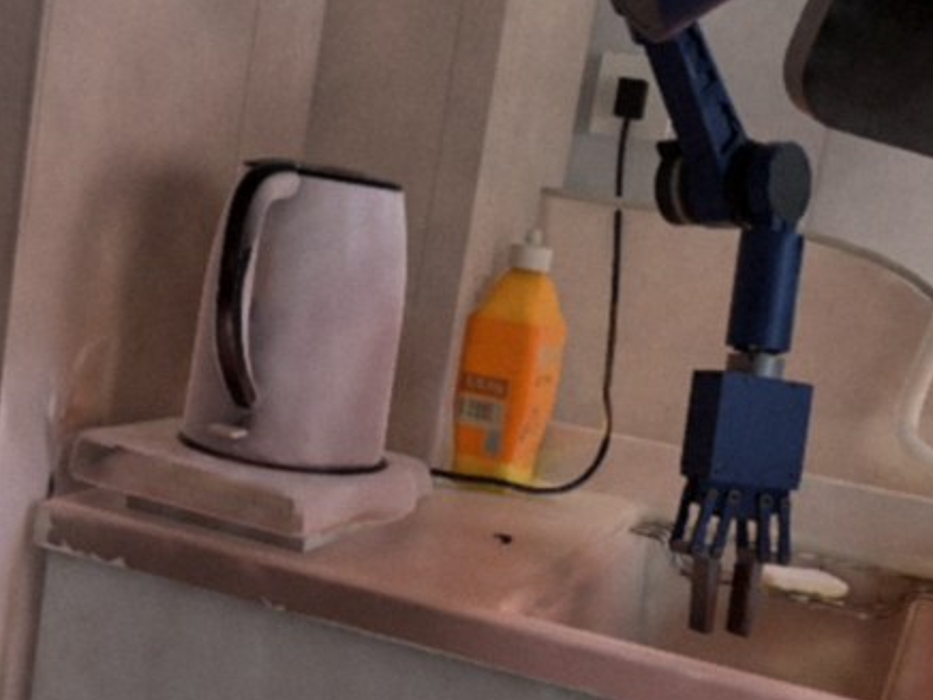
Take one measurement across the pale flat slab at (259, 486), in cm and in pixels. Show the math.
Physical size ~ 25.9 cm
Edges: (73, 455), (408, 512)
Size in the image = sqrt((408 - 73)**2 + (512 - 455)**2) = 340 px
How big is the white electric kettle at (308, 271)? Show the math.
Physical size ~ 22.3 cm
Edges: (278, 464), (325, 165)
Size in the image = sqrt((325 - 278)**2 + (464 - 165)**2) = 303 px
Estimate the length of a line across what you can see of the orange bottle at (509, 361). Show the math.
Physical size ~ 20.7 cm
Edges: (490, 477), (525, 267)
Size in the image = sqrt((525 - 490)**2 + (477 - 267)**2) = 213 px
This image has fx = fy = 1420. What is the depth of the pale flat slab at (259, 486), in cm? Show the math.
Distance = focal length * physical size / size in the image = 1420 * 25.9 / 340 = 108.2 cm
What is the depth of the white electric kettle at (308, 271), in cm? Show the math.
Distance = focal length * physical size / size in the image = 1420 * 22.3 / 303 = 104.5 cm
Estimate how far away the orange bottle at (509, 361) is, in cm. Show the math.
Distance = focal length * physical size / size in the image = 1420 * 20.7 / 213 = 138.0 cm
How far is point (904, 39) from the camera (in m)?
0.511
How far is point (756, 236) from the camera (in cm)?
104.7
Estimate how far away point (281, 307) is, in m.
1.040
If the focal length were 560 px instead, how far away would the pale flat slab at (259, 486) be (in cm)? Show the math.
Distance = focal length * physical size / size in the image = 560 * 25.9 / 340 = 42.7 cm
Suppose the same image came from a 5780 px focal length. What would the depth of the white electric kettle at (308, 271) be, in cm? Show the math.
Distance = focal length * physical size / size in the image = 5780 * 22.3 / 303 = 425.4 cm
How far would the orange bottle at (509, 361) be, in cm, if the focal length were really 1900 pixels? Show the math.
Distance = focal length * physical size / size in the image = 1900 * 20.7 / 213 = 184.6 cm
